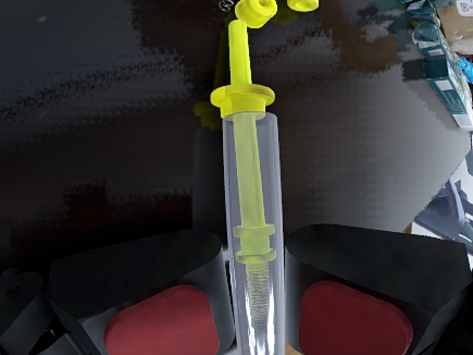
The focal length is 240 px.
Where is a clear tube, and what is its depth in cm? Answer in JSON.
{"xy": [261, 342], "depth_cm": 7.0}
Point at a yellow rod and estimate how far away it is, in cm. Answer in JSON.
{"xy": [241, 74], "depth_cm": 7.6}
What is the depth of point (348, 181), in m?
0.133
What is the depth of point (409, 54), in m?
0.174
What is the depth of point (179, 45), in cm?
7.4
